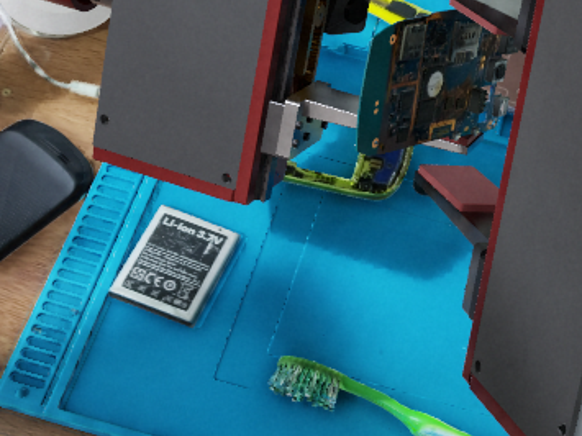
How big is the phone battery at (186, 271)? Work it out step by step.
Physical size ≈ 4.4 cm
Edge pixels: (136, 245), (214, 286)
Apparent size = sqrt((214 - 136)^2 + (286 - 245)^2) = 88 px
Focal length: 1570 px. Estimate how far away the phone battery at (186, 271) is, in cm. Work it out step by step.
Distance = focal length * physical size / apparent size = 1570 * 4.4 / 88 = 78.5 cm
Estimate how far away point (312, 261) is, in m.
0.773
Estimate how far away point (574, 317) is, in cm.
47.1
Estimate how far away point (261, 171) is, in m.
0.657
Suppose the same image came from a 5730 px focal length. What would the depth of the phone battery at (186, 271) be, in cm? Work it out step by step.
Distance = focal length * physical size / apparent size = 5730 * 4.4 / 88 = 286.5 cm
